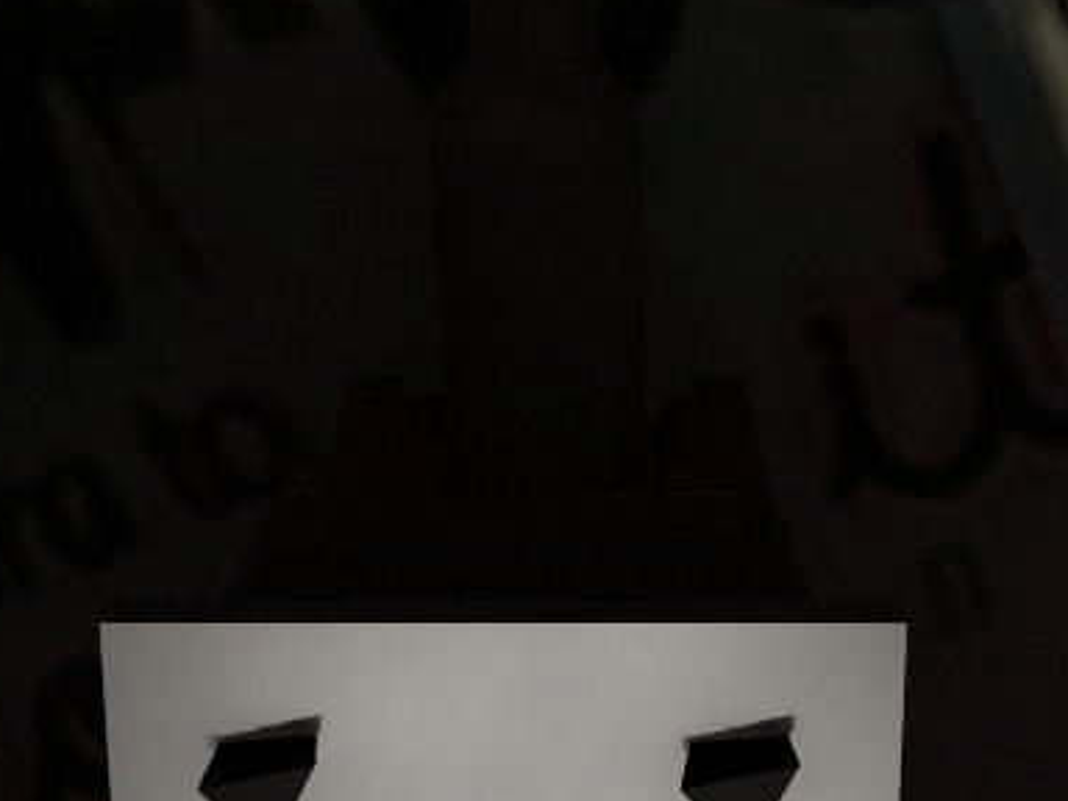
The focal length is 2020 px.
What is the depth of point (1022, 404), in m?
0.169
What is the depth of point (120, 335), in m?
0.169
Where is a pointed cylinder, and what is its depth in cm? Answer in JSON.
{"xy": [524, 421], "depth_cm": 14.6}
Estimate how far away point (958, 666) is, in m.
0.179
